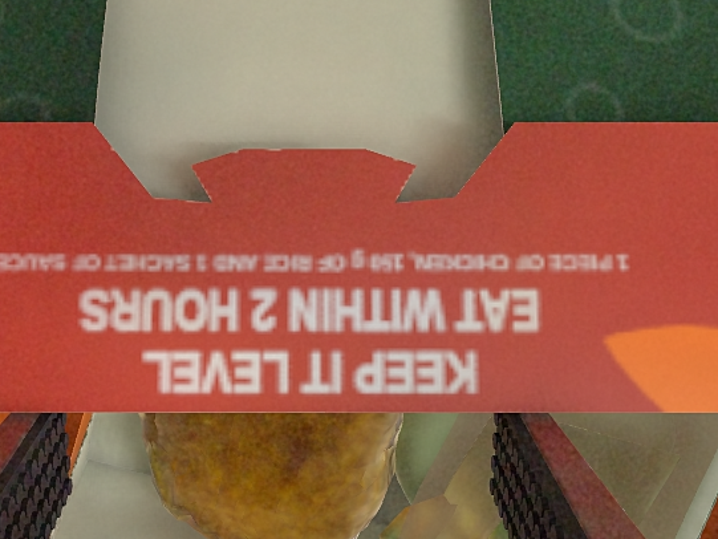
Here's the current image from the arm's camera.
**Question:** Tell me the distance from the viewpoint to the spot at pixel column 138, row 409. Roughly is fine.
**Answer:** Approximately 6 inches.

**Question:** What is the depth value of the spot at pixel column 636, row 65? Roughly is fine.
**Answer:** Looks like 7 inches.

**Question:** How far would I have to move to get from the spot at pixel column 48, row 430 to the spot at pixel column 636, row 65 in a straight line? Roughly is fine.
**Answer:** My estimate is 5 inches.

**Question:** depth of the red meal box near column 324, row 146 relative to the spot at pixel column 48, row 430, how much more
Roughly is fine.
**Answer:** Depth difference is 1 inch.

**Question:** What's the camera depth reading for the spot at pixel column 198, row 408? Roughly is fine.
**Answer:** The camera is 6 inches from the spot at pixel column 198, row 408.

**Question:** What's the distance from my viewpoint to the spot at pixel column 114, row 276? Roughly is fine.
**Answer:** I'd estimate 6 inches.

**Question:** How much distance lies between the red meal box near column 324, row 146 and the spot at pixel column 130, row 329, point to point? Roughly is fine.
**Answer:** approx 2 inches

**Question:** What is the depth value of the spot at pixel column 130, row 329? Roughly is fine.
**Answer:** Roughly 6 inches.

